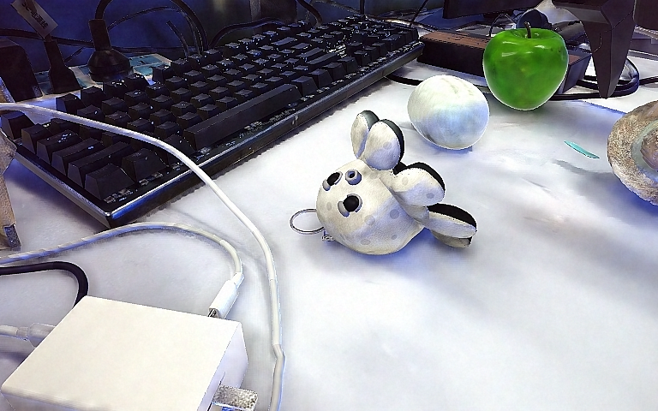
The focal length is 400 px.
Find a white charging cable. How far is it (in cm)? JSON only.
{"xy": [273, 293], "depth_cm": 19.6}
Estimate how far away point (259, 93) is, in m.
0.345
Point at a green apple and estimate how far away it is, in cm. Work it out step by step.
Location: (539, 60)
Edge pixels: (484, 53), (563, 79)
Size in the image = sqrt((563 - 484)**2 + (79 - 53)**2) = 83 px
Actual size ~ 7.9 cm
Distance = focal length * actual size / size in the image = 400 * 7.9 / 83 = 38.1 cm
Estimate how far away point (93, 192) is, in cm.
23.9
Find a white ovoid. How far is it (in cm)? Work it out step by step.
Location: (457, 116)
Edge pixels: (412, 93), (485, 130)
Size in the image = sqrt((485 - 412)**2 + (130 - 93)**2) = 82 px
Actual size ~ 6.8 cm
Distance = focal length * actual size / size in the image = 400 * 6.8 / 82 = 33.2 cm
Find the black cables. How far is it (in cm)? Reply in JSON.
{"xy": [80, 296], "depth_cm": 19.9}
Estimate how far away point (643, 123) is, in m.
0.269
